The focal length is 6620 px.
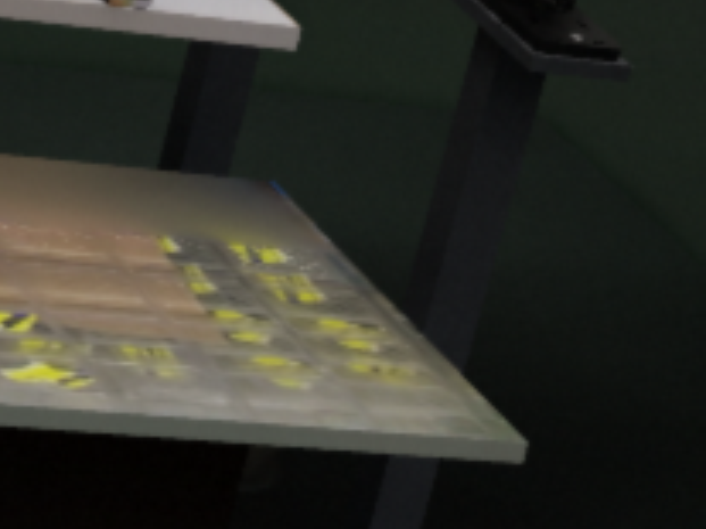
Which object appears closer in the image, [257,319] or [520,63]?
[257,319]

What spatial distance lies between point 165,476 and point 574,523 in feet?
5.55

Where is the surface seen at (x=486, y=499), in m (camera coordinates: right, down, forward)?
(0.122, 0.216, 6.083)

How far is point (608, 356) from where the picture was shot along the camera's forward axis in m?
6.55

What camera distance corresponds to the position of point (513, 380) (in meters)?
6.41

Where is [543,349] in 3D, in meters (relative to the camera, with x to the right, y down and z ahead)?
(0.188, 0.084, 6.516)

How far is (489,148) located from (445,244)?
80 millimetres

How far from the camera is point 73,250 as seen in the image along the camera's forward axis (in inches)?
177.98

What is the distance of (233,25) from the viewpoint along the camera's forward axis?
4.65 m

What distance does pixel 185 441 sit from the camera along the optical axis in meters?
4.42

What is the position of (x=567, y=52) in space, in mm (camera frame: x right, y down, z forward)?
(153, -151, 4715)

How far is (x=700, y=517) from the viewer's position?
618.3cm

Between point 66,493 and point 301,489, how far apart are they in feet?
5.23

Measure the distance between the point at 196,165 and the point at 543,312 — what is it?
140.1 centimetres

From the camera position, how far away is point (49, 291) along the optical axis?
4432 mm

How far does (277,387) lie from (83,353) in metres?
0.13

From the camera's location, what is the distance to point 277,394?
4356 millimetres

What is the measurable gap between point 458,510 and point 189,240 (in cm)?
147.4

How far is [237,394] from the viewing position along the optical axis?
433.7 centimetres
